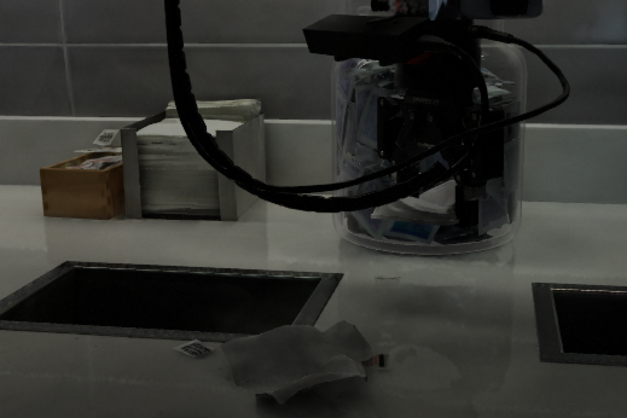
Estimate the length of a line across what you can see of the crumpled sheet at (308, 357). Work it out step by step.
Real size ≈ 10.4 cm
Edge pixels: (233, 377), (367, 342)
Apparent size = √((367 − 233)² + (377 − 342)²) = 138 px
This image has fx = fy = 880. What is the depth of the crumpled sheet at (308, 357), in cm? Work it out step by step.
Depth = focal length × real size ÷ apparent size = 880 × 10.4 ÷ 138 = 66.3 cm
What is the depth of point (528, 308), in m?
0.77
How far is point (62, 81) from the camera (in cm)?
125.7
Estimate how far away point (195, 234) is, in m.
1.01
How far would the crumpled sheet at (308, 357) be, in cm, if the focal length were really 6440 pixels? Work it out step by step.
Depth = focal length × real size ÷ apparent size = 6440 × 10.4 ÷ 138 = 485.3 cm
